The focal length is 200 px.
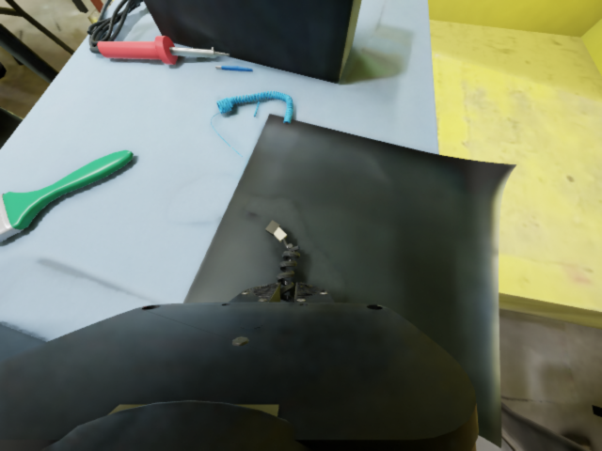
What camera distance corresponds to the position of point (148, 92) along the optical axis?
0.293 meters

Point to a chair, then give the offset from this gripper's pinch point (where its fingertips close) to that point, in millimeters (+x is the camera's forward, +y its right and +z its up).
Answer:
(48, 71), offset (241, -531, 391)

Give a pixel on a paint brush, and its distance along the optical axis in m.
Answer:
(22,209), 0.221 m

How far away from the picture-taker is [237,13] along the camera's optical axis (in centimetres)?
25.9

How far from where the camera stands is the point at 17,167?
0.253 meters

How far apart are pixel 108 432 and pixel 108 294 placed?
267 millimetres

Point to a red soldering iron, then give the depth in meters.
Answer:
(169, 53), 0.299 meters

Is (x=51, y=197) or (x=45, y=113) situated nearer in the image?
(x=51, y=197)

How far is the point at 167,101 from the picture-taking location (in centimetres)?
28.8

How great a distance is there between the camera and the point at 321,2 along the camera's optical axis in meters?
0.222

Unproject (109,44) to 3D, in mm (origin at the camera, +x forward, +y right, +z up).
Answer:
(296, -284, 269)

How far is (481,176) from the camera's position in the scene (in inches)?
9.02

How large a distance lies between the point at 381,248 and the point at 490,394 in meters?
0.148

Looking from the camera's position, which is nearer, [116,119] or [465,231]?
[465,231]

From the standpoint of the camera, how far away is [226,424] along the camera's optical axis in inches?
0.71

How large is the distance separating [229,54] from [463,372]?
1.402 feet

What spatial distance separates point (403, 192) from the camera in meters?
0.240

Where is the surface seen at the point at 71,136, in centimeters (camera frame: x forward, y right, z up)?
(26.8, -30.8, 11.9)

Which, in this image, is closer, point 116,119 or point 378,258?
point 378,258

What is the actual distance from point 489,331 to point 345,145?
9.68 inches
